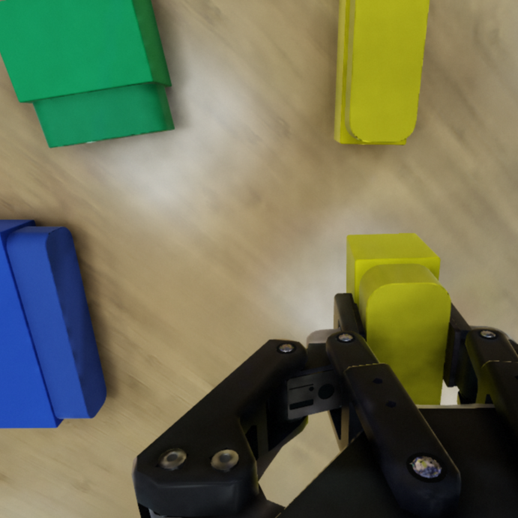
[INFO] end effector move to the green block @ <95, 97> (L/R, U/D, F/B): 13.2 cm to the left, 8.5 cm up and 5.7 cm forward.
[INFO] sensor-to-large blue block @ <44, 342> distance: 24.1 cm.
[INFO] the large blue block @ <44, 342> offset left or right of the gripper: 18.8 cm to the left.
